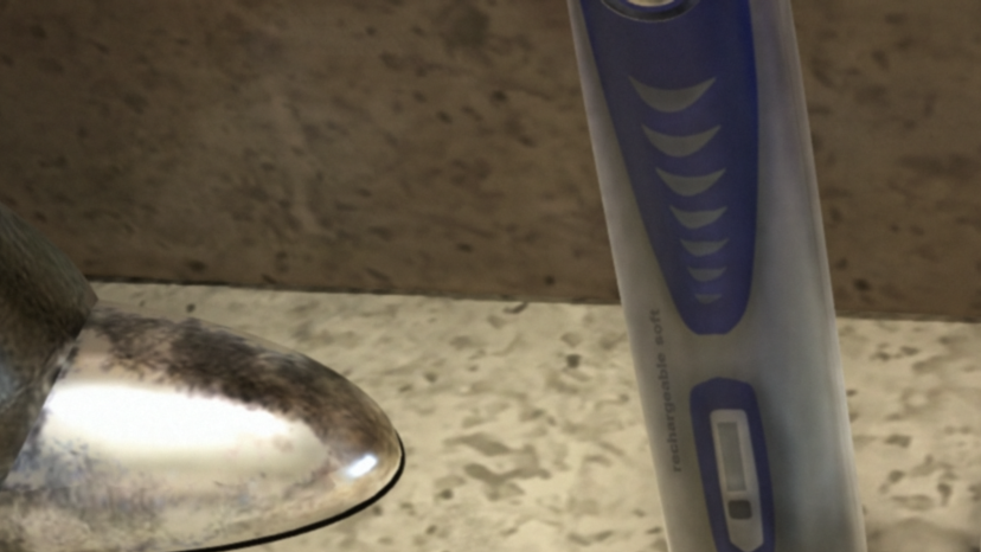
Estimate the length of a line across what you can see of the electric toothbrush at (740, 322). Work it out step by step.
Actual size ~ 2.7 cm
Edge pixels: (629, 341), (833, 307)
Size in the image = sqrt((833 - 629)**2 + (341 - 307)**2) = 207 px
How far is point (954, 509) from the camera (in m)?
0.349
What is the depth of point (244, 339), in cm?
37.8
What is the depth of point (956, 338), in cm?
37.4
